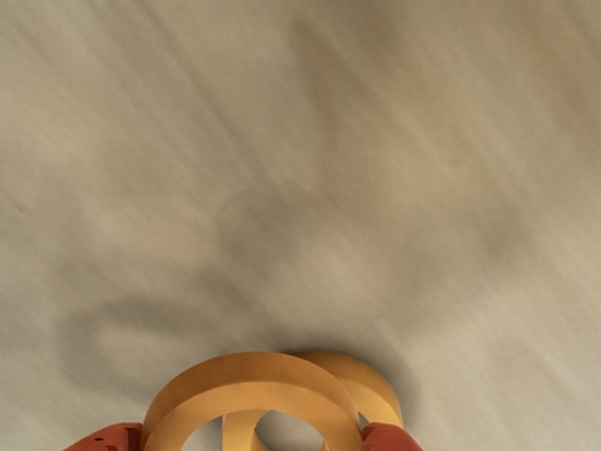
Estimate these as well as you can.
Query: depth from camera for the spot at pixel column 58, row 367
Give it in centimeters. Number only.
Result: 19.6
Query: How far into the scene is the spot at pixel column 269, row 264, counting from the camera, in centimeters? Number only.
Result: 18.2
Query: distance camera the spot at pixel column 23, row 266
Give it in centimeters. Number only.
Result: 18.1
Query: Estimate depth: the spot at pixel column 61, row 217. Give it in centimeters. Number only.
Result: 17.5
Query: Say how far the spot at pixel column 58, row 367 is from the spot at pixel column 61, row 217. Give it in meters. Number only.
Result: 0.041
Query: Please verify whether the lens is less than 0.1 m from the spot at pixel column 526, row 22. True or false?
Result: False
